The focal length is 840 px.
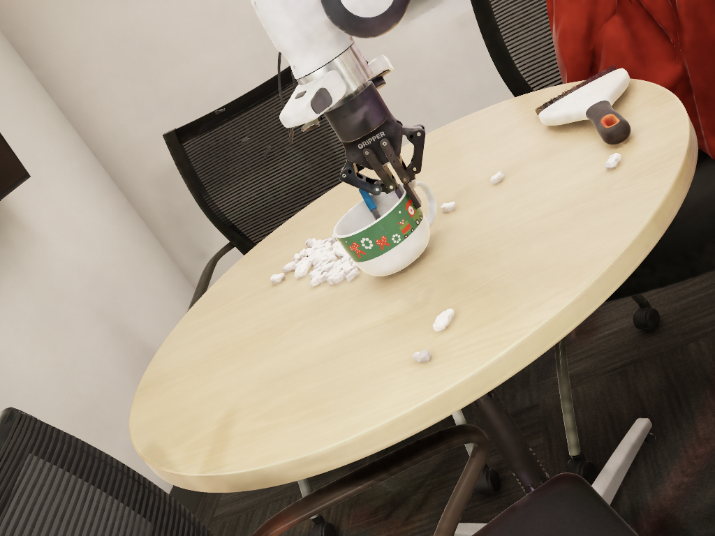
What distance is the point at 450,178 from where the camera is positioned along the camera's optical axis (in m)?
1.358

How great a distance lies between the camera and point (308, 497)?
1.018 m

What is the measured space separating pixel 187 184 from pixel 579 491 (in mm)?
1364

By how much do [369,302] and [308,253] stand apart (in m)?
0.305

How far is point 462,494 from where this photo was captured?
103.7 centimetres

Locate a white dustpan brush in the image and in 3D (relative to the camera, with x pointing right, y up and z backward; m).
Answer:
(580, 105), at (0.321, 0.235, -1.207)

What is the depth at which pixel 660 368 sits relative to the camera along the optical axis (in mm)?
1857

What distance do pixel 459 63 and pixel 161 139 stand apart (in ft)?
3.225

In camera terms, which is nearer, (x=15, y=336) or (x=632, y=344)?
(x=632, y=344)

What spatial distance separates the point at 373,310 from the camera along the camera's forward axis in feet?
3.578

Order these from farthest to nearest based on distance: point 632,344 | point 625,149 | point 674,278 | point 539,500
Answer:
point 632,344
point 674,278
point 625,149
point 539,500

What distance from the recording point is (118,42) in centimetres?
257.5

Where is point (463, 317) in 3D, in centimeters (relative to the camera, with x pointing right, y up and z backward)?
(11.9, -5.6, -94.0)

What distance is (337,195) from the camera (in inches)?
64.29

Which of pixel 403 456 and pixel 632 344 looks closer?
pixel 403 456

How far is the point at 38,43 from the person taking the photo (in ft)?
8.576

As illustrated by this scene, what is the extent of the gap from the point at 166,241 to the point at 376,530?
4.518ft

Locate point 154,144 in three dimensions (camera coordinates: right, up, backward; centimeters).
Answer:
(-65.8, 40.0, -272.1)
